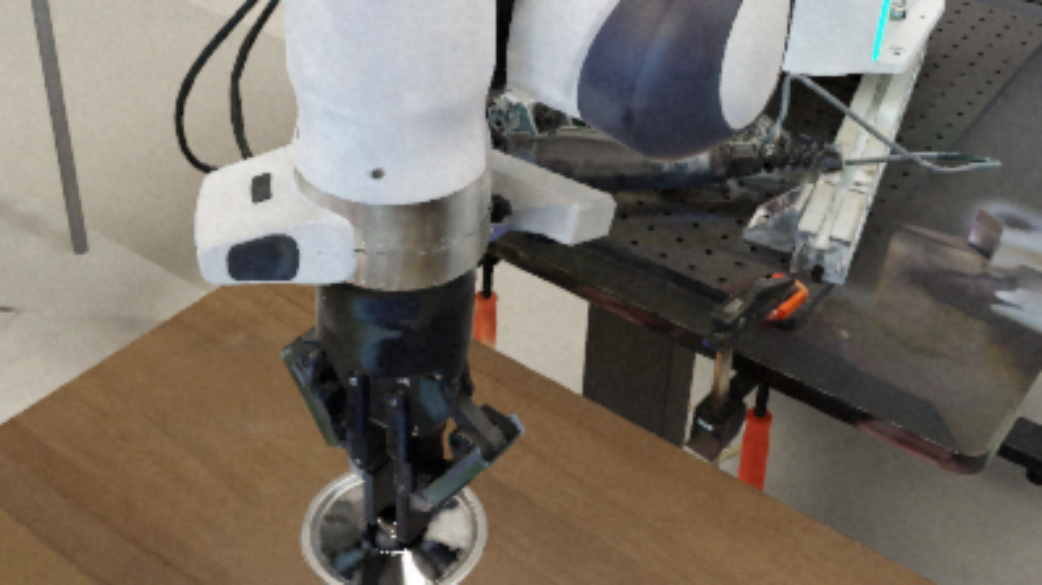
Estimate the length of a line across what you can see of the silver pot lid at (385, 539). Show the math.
Actual size: about 9.6 cm
Edge pixels: (302, 528), (482, 553)
Size in pixels = sqrt((482 - 302)^2 + (553 - 528)^2) = 182 px
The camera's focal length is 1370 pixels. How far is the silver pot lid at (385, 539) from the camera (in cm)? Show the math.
Distance = focal length * actual size / size in pixels = 1370 * 9.6 / 182 = 72.3 cm
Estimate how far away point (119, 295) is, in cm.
227.2
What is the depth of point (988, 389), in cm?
94.0
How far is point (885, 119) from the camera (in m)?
1.146
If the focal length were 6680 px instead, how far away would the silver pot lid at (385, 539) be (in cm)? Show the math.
Distance = focal length * actual size / size in pixels = 6680 * 9.6 / 182 = 352.4 cm
